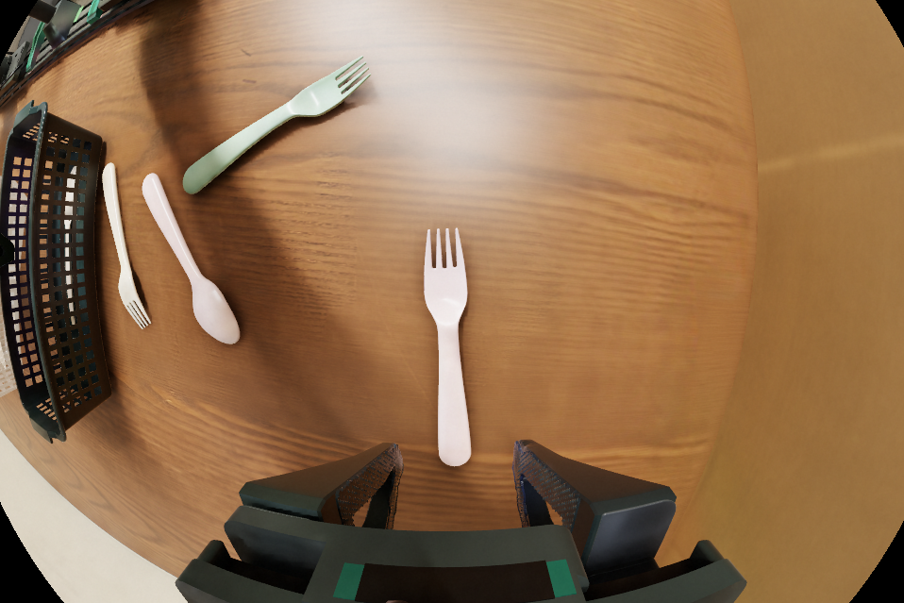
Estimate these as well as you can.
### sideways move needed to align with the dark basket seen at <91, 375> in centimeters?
Probably 34.5 cm to the left.

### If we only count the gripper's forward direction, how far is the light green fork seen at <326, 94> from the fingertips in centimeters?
That'd be 8.2 cm.

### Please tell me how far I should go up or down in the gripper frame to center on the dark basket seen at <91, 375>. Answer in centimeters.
The TCP, moving up or down in the gripper frame to center on the dark basket seen at <91, 375>, needs to go 2.2 cm down.

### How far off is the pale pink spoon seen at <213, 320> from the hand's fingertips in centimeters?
18.9 cm.

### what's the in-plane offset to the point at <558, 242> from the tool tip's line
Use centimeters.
Shift it 6.3 cm to the right and 8.7 cm up.

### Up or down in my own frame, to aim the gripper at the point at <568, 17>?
In the gripper's own frame, pointing straight at the point at <568, 17> requires the gripper to move up.

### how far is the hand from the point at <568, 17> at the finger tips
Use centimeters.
Around 28.1 cm to the point at <568, 17>.

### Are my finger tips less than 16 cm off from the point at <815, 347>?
Nope.

